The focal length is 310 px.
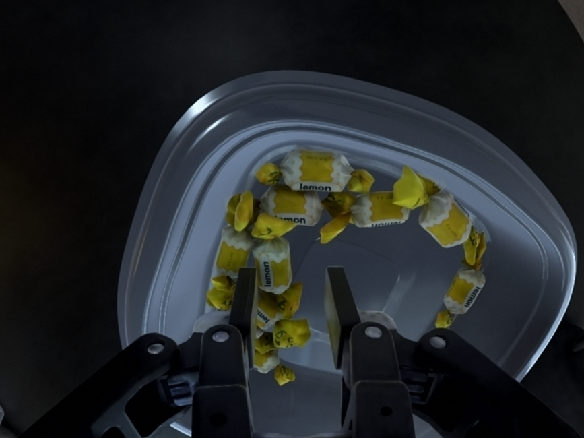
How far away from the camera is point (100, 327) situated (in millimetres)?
176

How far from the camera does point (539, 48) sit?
10.0cm

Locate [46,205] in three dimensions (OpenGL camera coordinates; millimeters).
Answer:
(-143, 10, -144)

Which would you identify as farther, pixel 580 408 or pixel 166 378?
pixel 580 408

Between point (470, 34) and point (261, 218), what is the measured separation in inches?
4.72

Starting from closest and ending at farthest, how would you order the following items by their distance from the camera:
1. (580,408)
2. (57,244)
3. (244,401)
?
(244,401) < (580,408) < (57,244)

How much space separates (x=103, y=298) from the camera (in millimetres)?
165

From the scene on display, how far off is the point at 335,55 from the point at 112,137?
10.6 cm

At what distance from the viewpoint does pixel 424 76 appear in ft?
0.370

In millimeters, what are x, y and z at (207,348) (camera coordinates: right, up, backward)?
(-22, -34, -75)

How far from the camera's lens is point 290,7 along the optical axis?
106 mm

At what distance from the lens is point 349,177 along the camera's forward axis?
0.119m

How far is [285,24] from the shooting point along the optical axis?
0.109 meters

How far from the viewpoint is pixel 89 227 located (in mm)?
147

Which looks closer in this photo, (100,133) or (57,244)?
(100,133)

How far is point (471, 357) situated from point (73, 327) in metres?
0.238

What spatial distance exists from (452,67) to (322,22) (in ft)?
0.186

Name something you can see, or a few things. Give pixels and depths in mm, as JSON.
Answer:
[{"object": "candy", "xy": [302, 161], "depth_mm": 115}, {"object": "sweet", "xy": [278, 258], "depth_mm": 129}]
